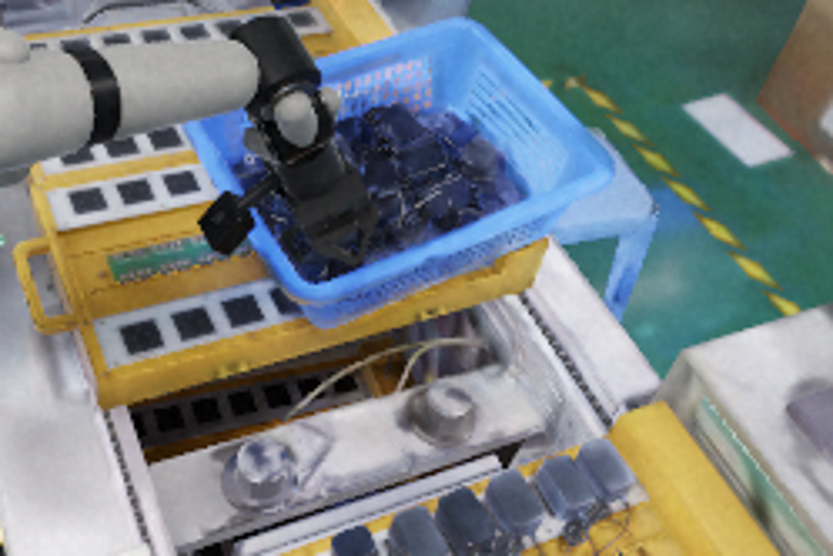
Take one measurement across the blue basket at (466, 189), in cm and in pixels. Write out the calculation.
Actual size: about 31.7 cm
Opposite edges: (367, 43), (461, 272)
Size in the image = sqrt((461 - 367)^2 + (272 - 43)^2) = 248 px
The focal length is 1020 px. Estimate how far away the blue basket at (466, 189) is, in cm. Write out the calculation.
Depth = focal length * actual size / size in the image = 1020 * 31.7 / 248 = 130.4 cm
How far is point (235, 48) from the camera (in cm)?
72.0
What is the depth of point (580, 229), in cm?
180.2
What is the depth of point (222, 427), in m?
1.526
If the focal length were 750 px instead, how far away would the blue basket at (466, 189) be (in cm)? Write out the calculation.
Depth = focal length * actual size / size in the image = 750 * 31.7 / 248 = 95.9 cm
